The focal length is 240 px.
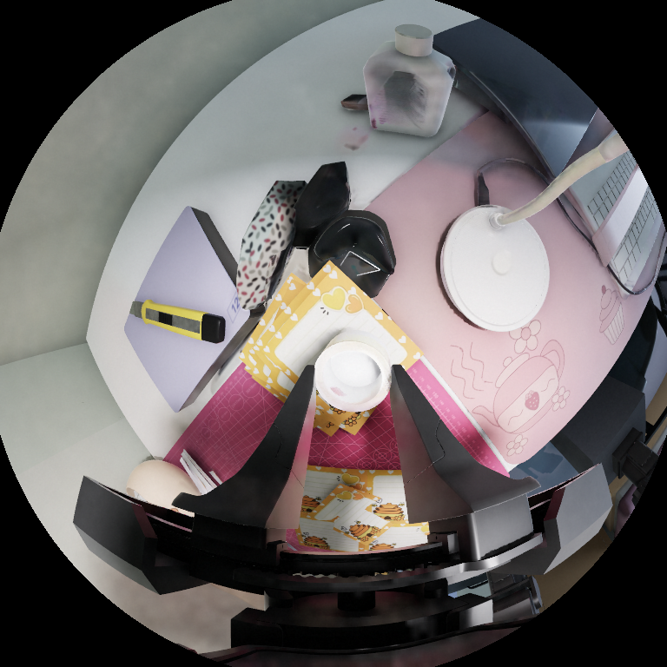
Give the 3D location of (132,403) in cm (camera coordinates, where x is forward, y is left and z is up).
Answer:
(29.5, 34.1, -11.9)

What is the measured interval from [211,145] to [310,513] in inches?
18.39

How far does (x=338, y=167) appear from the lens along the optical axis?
0.506 ft

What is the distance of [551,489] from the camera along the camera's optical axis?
0.055 meters

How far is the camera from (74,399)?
246 millimetres

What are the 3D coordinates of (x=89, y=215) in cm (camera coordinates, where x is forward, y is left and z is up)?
(18.3, 35.0, 16.9)

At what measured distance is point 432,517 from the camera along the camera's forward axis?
2.37 inches

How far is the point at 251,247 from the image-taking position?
17.1cm

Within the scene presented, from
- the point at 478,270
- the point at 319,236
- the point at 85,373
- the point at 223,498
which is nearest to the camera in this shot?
the point at 223,498

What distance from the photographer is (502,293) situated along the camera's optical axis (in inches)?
5.69

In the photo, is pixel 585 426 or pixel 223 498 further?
pixel 585 426

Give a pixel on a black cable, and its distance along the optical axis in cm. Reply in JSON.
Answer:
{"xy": [484, 191], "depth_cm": 14.1}

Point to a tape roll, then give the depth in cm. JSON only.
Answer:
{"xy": [360, 359], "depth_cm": 11.9}

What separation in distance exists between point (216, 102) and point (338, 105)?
17.9cm

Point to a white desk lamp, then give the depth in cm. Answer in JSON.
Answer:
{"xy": [486, 279], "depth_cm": 14.6}

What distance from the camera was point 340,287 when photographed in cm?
16.8

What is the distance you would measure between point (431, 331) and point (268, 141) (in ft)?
0.803

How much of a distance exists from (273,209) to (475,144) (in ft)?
0.643

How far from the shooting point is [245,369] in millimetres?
220

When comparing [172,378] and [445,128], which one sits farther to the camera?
[172,378]
